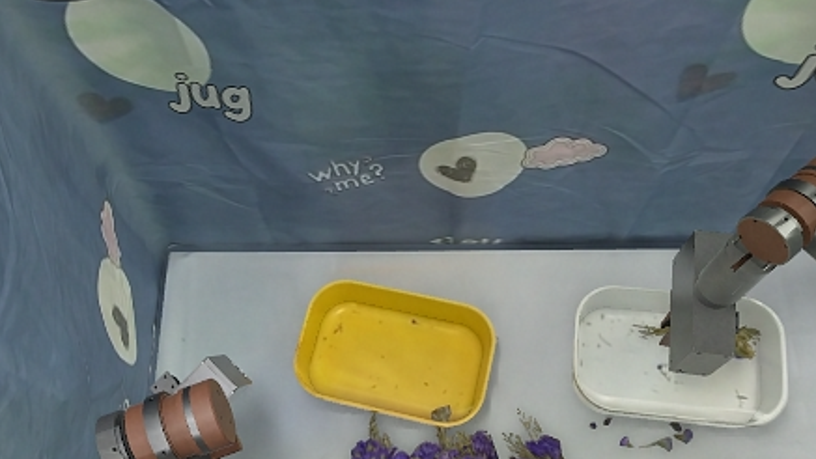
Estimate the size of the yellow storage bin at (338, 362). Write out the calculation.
True size ≈ 24.6 cm
Opposite edges: (300, 331), (489, 373)
Size in the image = √((489 - 300)² + (373 - 331)²) = 194 px
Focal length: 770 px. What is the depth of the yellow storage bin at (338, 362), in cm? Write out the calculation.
Distance from the camera = focal length × true size / size in the image = 770 × 24.6 / 194 = 97.6 cm
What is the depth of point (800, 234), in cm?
68.1
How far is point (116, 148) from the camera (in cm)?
88.2
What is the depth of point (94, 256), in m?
0.821
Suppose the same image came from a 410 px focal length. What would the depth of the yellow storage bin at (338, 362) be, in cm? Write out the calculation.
Distance from the camera = focal length × true size / size in the image = 410 × 24.6 / 194 = 52.0 cm
